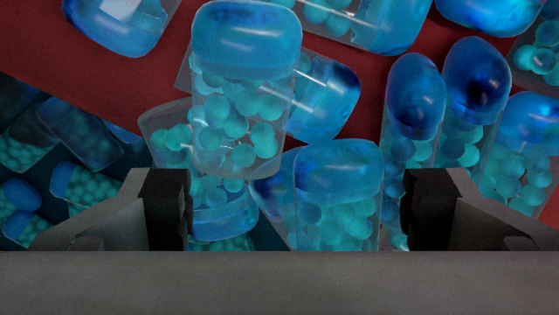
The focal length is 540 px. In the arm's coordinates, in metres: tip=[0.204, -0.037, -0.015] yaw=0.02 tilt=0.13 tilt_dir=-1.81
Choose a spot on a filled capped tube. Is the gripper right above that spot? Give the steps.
Filled capped tube: pixel (246, 113)
Going straight down, the gripper lands at: (297, 73)
Gap right in the image ≈ -0.018 m
Gap up in the image ≈ -0.006 m
Image right, in the arm's axes = (cos(yaw), sin(yaw)) = (cos(0.02), sin(0.02)) = (1.000, 0.020)
Image up, in the arm's axes = (-sin(yaw), cos(yaw)) = (-0.020, 1.000)
Move = gap right × image right + gap up × image up = -0.018 × (1.000, 0.020) + (-0.006) × (-0.020, 1.000) = (-0.018, -0.006) m
Target = tip + move = (0.204, -0.037) + (-0.018, -0.006) = (0.186, -0.043) m
Length of the move = √((-0.018)² + (-0.006)²) = 0.019 m
Lined up (within 0.02 m)? 0.019 < 0.02, so yes
